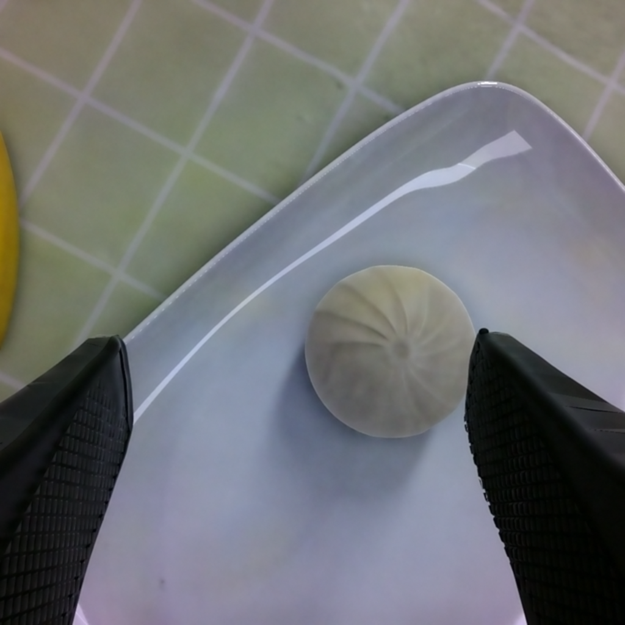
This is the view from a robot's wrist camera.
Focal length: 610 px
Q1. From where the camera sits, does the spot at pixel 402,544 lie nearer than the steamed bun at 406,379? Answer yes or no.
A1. No.

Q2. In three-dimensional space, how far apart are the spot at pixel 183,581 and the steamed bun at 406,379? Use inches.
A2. 4.0 inches.

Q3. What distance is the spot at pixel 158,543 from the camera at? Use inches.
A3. 7.7 inches.

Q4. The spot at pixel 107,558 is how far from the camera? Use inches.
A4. 7.6 inches.

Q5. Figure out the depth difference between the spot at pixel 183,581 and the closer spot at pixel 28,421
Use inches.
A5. 4.5 inches.

